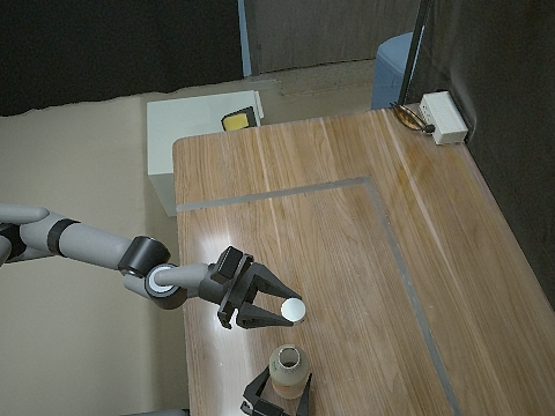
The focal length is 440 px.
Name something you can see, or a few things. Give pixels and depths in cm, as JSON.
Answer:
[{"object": "bottle", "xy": [290, 372], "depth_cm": 66.6}, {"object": "white power outlet box", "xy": [453, 126], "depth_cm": 106.9}]

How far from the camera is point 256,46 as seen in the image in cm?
235.3

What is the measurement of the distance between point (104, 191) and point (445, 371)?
1.787 metres

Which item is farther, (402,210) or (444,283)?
(402,210)

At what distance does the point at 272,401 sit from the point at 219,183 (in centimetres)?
50.6

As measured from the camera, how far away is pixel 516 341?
83.5 cm

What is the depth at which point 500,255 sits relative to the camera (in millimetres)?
932

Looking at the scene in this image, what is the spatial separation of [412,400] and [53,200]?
1897 mm

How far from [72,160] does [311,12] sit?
4.706ft

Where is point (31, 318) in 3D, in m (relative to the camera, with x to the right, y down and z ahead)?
(-0.994, 0.448, 1.807)

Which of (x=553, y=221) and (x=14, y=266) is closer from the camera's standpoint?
(x=553, y=221)

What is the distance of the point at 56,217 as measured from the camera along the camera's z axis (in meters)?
0.748

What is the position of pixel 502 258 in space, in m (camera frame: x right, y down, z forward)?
(0.486, 0.109, 0.929)

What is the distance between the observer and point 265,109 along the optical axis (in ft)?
7.810

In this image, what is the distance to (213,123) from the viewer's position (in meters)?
1.890

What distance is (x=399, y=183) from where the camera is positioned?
3.417ft

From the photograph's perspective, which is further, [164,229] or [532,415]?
[164,229]

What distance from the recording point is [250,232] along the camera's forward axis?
3.229ft
